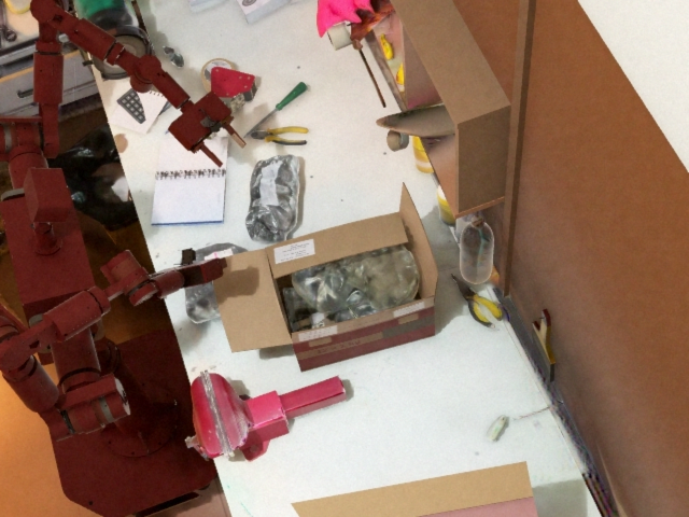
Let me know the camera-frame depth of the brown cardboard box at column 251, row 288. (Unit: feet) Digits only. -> 8.4
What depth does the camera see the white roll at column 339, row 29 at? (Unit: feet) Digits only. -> 8.7
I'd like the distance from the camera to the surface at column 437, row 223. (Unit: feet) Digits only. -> 9.2
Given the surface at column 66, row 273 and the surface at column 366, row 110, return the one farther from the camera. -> surface at column 366, row 110
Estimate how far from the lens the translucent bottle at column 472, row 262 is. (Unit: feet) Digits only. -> 8.5
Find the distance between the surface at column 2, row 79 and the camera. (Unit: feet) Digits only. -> 11.4
